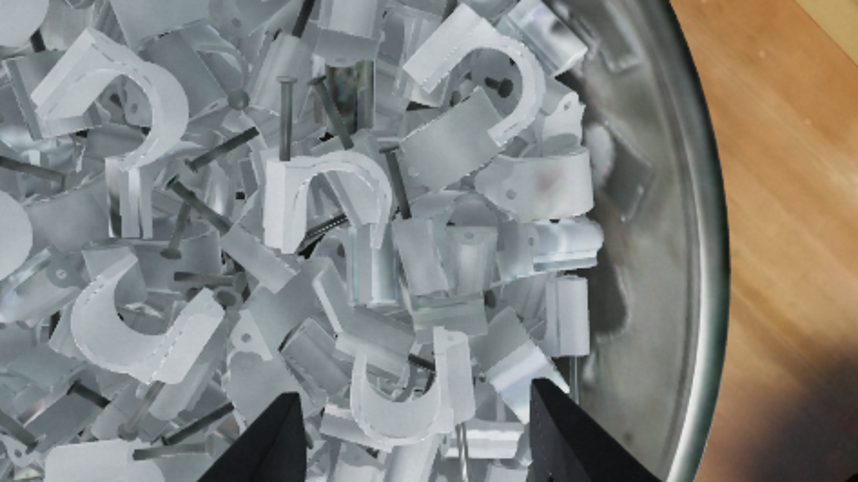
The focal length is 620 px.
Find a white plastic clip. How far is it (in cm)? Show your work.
Pixel: (421, 415)
Endpoints: (350, 407), (475, 404)
Apparent size = √((475 − 350)² + (407 − 404)²) = 125 px
True size ≈ 2.3 cm
Distance from the camera = focal length × true size ÷ apparent size = 620 × 2.3 ÷ 125 = 11.4 cm
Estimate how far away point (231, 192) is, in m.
0.129
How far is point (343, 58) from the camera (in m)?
0.120
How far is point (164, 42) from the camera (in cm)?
11.6
